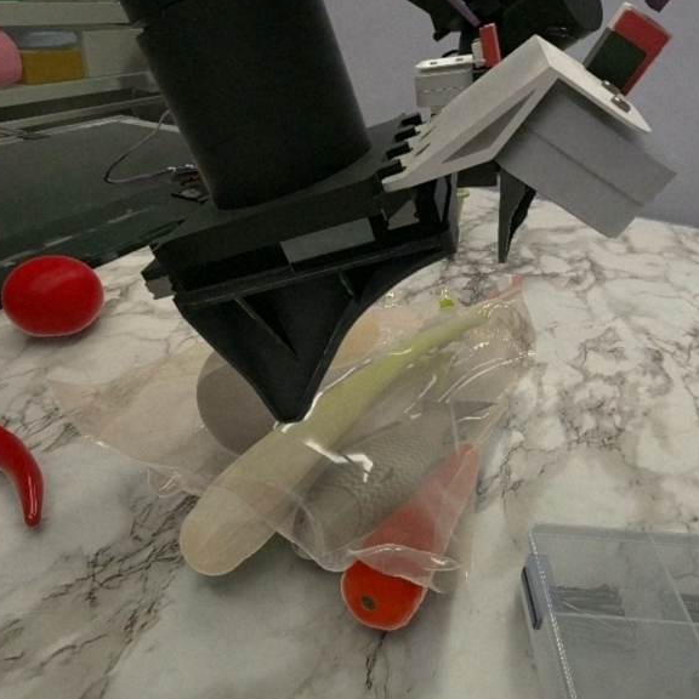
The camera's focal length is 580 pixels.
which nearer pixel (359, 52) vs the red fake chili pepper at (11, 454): the red fake chili pepper at (11, 454)
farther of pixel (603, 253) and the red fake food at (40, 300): pixel (603, 253)
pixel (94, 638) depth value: 29.6 centimetres
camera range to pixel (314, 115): 16.8 centimetres
